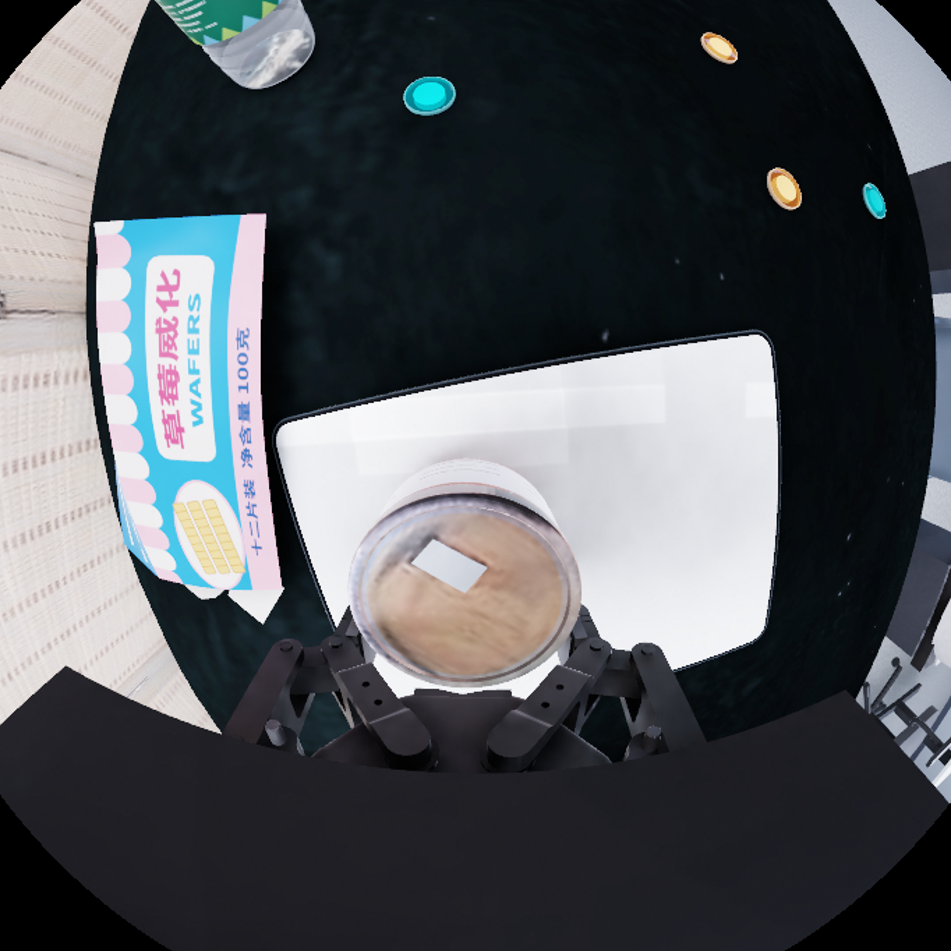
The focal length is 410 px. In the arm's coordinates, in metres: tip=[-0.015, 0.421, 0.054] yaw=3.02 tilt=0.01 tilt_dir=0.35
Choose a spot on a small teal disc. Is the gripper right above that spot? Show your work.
Small teal disc: at (431, 89)
Where the gripper would land: (469, 586)
Offset right in the image ≈ -0.021 m
Offset up in the image ≈ 0.273 m
Image right, in the arm's axes = (cos(yaw), sin(yaw)) = (cos(3.02), sin(3.02)) = (-0.993, 0.121)
Image up, in the arm's axes = (-sin(yaw), cos(yaw)) = (-0.121, -0.993)
Move = offset right * image right + offset up * image up = -0.021 * (-0.993, 0.121) + 0.273 * (-0.121, -0.993) = (-0.012, -0.274) m
New position = tip + move = (-0.015, 0.421) + (-0.012, -0.274) = (-0.027, 0.147) m
Distance to move = sqrt((-0.012)^2 + (-0.274)^2) = 0.274 m
Lined up (within 0.02 m)? 0.274 >= 0.02, so no
